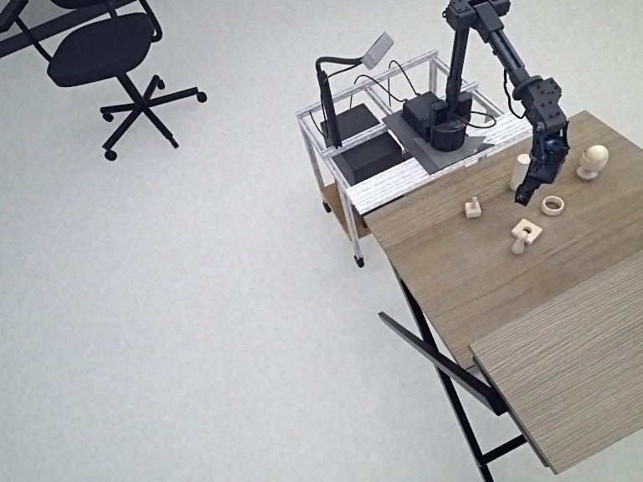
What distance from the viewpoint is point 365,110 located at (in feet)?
4.189

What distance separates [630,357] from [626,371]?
22 mm

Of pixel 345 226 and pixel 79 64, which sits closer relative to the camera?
pixel 345 226

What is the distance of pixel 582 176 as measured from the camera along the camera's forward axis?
2.959 ft

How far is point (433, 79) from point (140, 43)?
132.6cm

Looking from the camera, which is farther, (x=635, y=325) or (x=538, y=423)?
(x=635, y=325)

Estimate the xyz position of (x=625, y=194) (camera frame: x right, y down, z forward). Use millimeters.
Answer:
(654, -100, 863)

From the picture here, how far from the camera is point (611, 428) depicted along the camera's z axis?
53.7 centimetres

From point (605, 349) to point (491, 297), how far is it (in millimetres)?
229

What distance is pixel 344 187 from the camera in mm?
1074

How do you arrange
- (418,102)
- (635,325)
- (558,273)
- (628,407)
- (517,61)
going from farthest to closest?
(418,102), (558,273), (517,61), (635,325), (628,407)

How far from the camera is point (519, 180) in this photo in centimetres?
89.2

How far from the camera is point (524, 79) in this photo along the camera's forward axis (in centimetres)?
66.3

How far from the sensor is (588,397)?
1.845 feet

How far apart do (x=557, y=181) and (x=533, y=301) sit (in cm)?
31.5

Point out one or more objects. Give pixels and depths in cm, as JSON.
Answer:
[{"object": "wooden egg cup", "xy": [589, 166], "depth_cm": 86.7}, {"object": "square wooden block", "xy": [534, 232], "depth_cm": 84.6}]

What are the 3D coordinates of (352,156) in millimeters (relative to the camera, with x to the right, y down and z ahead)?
(90, -247, 1177)

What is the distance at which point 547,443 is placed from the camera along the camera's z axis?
1.780 feet
